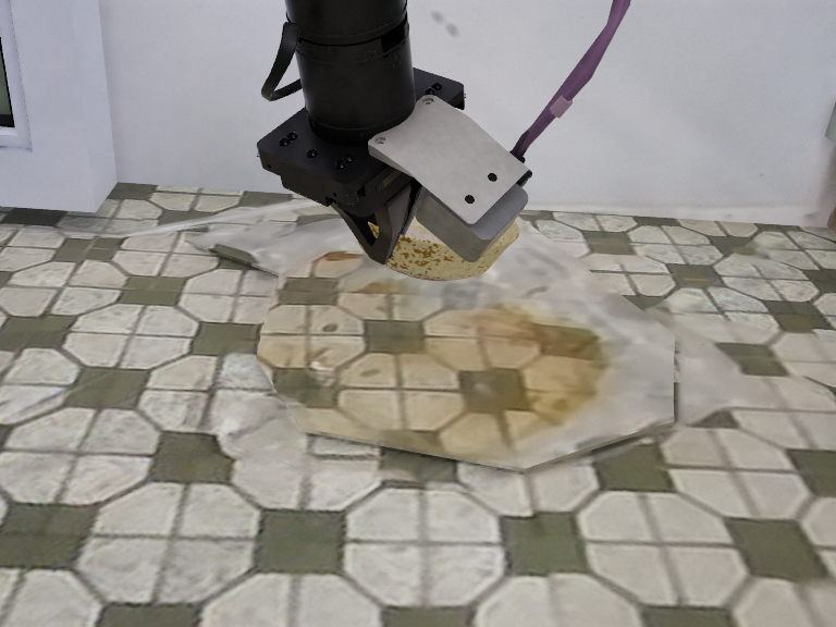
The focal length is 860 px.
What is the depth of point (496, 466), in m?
0.483
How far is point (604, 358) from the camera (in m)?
0.587
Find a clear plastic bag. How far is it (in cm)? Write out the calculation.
Pixel: (347, 319)
Edges: (260, 339), (674, 347)
Size in the image = √((674 - 260)² + (347 - 339)²) = 414 px
Actual size ≈ 28.9 cm
Distance from the camera = focal length · actual size / size in the image = 860 · 28.9 / 414 = 60.0 cm
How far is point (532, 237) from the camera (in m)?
0.750
